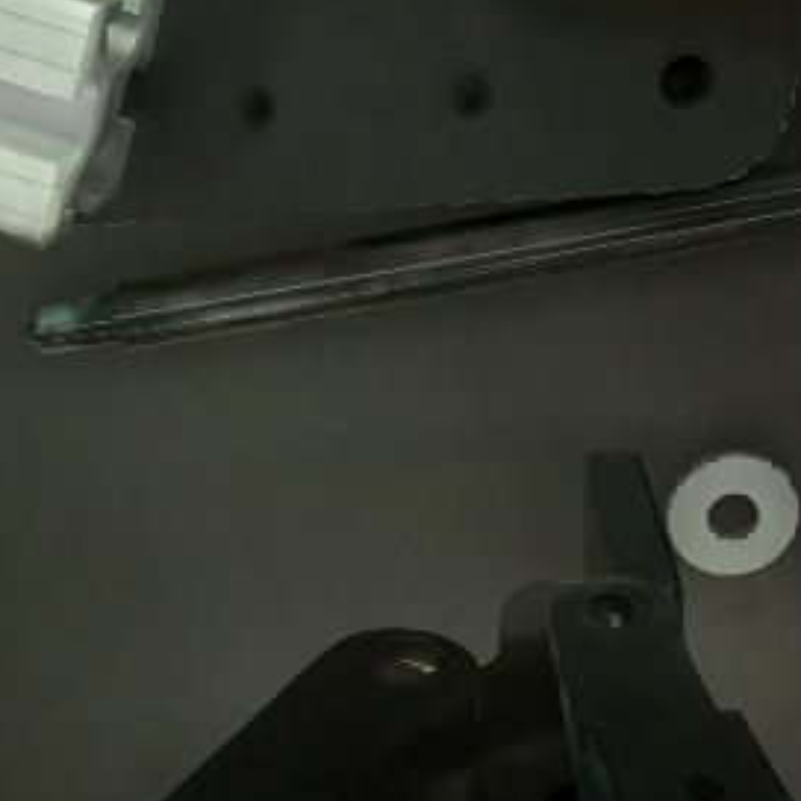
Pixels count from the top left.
**Question:** I'm aiming for the pen @ (295, 284): left or right from here? Return JSON.
**Answer:** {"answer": "left"}

**Question:** Where is the washer @ (720, 472) vertically relative to where my hand is pointing, in the wrist camera image in m? Return JSON. Count down as positive.
**Answer:** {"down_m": -0.001}

**Question:** how far in front of the tool tip is the pen @ (295, 284), along the approach
Measure in m. Return JSON.
**Answer:** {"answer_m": 0.005}

